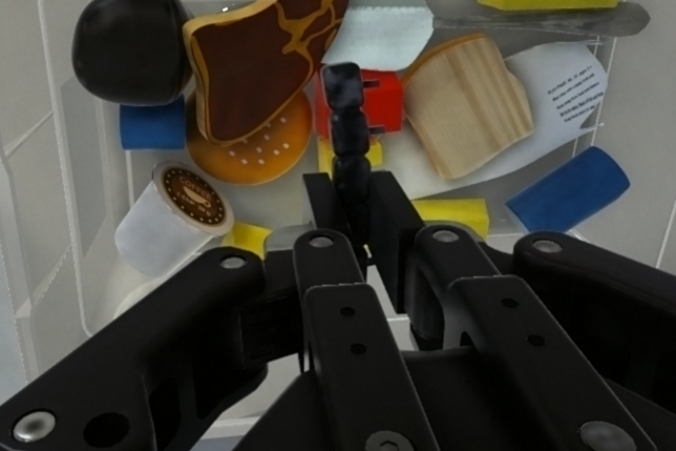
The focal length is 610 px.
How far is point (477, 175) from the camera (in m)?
0.35
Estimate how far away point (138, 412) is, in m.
0.08
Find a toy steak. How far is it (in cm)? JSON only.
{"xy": [259, 75], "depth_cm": 28.2}
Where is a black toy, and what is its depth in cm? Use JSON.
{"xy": [139, 40], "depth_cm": 25.1}
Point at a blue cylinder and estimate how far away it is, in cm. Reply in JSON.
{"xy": [545, 198], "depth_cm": 33.9}
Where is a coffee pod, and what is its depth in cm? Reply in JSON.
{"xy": [176, 206], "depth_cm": 29.3}
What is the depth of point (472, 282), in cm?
10.2
